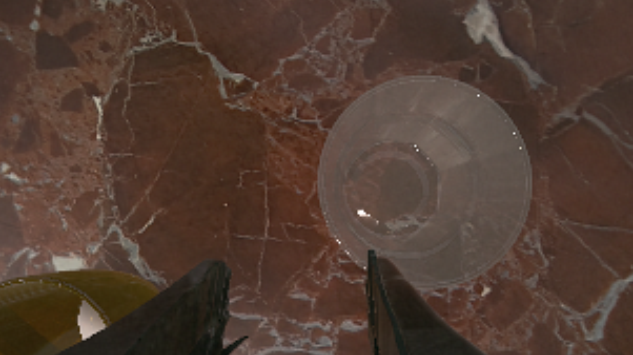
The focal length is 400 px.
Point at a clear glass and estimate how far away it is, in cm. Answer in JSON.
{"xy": [451, 204], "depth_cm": 21.8}
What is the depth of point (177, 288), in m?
0.07
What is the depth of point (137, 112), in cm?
24.6
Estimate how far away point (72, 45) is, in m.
0.25
